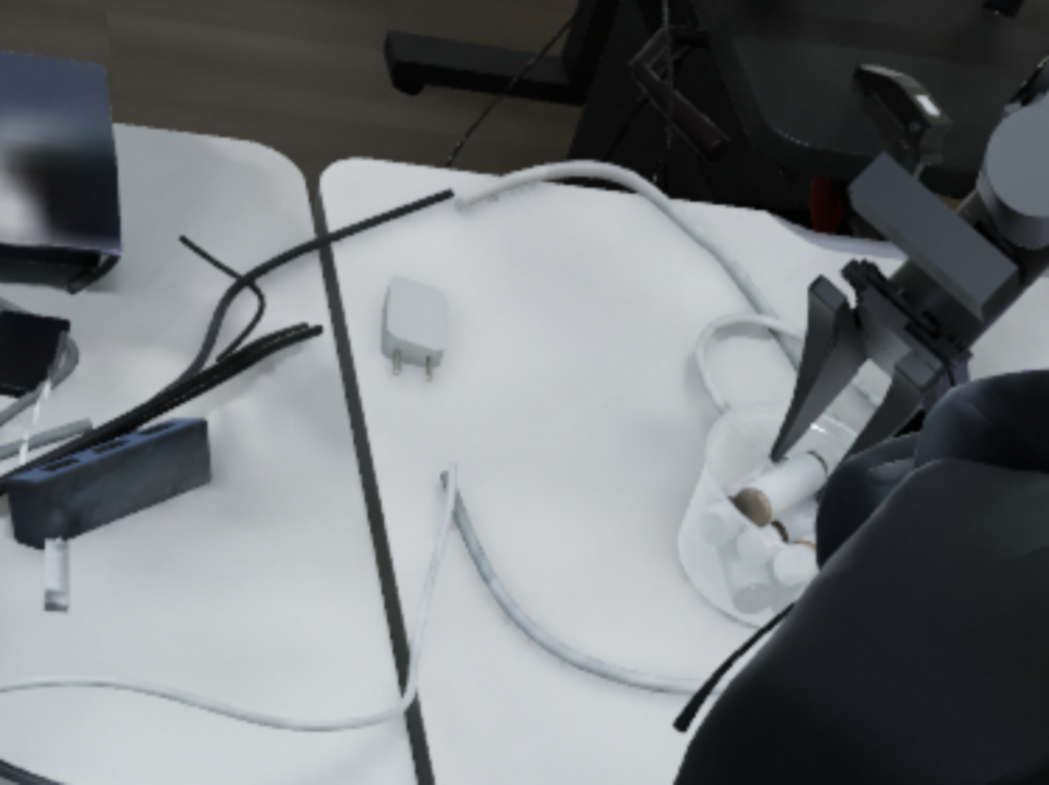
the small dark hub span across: 4.0 cm
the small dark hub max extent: 10.8 cm
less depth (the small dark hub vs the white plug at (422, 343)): the small dark hub
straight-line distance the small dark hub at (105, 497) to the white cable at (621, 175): 47.9 cm
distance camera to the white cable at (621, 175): 126.0 cm
